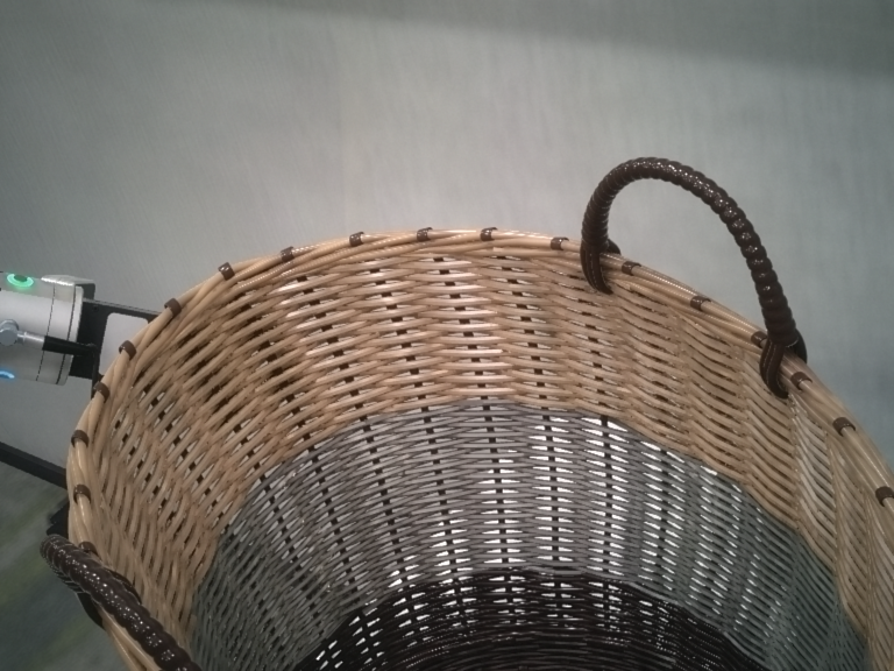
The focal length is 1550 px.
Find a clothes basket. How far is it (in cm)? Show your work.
Location: (113, 565)
Edge pixels: (83, 413), (850, 413)
Size in pixels = 850 - 83 = 767 px
Actual size: about 37.0 cm
Depth = focal length * actual size / size in pixels = 1550 * 37.0 / 767 = 74.8 cm
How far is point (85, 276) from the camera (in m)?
1.834
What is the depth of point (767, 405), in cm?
76.8
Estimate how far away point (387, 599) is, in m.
0.966
